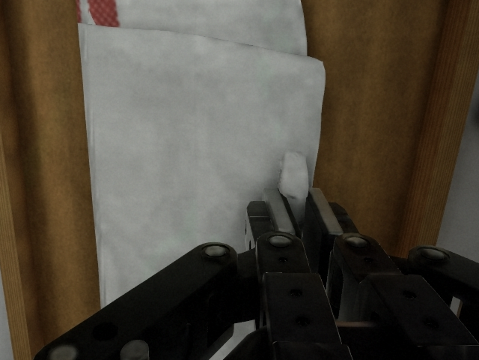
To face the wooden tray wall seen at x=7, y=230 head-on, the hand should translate 109 mm left and 12 mm down.
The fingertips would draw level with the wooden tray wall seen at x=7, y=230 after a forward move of 11 mm.
